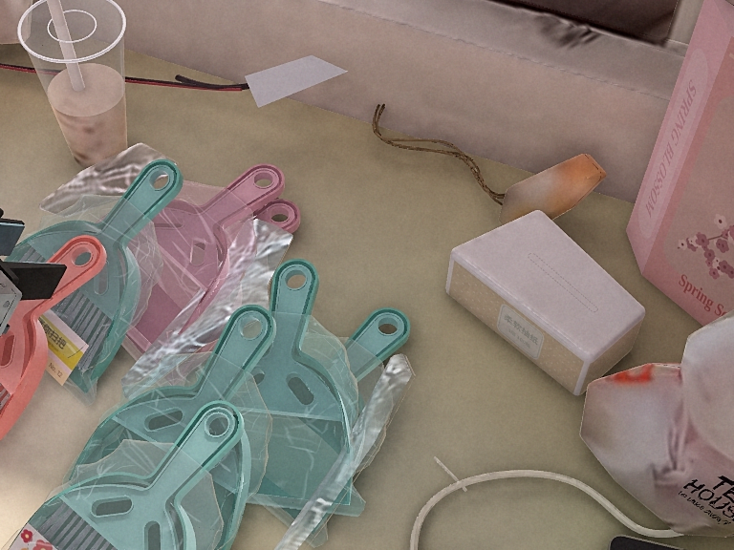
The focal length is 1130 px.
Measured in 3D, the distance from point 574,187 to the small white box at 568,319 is 0.14 metres.
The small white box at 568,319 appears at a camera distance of 0.90 metres.
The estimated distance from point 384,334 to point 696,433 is 0.26 metres.
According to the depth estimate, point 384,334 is 0.93 metres from the camera.
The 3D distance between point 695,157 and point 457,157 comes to 0.25 metres.
